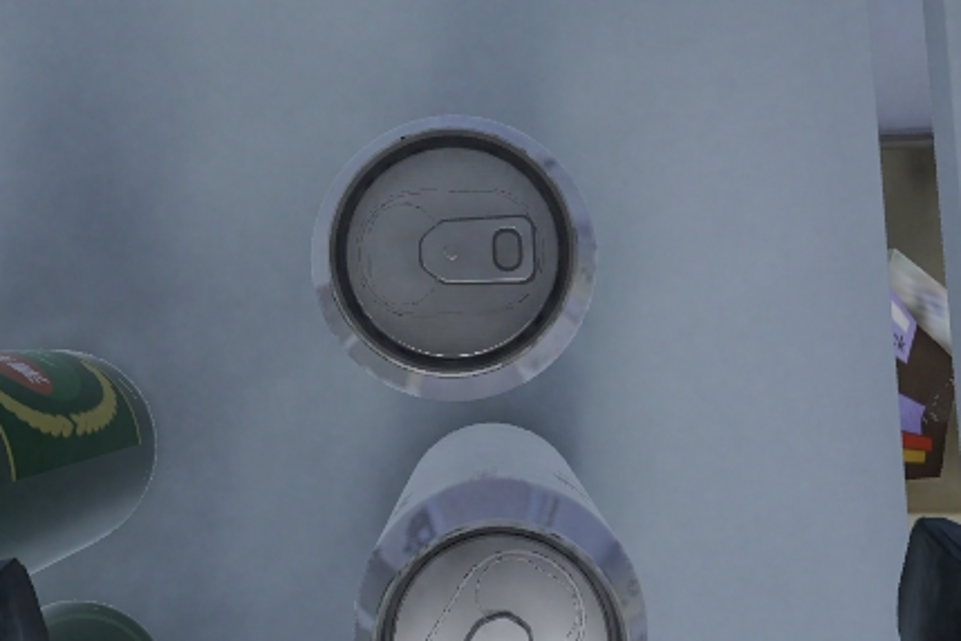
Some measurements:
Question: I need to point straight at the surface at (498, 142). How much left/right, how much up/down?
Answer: right by 1.0 centimetres, up by 0.8 centimetres

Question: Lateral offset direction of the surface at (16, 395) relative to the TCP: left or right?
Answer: left

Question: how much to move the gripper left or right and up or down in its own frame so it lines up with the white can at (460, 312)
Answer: right by 0.2 centimetres, down by 2.6 centimetres

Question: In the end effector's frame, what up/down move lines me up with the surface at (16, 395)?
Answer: down by 7.9 centimetres

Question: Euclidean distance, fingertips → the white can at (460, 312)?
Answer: roughly 11.0 centimetres

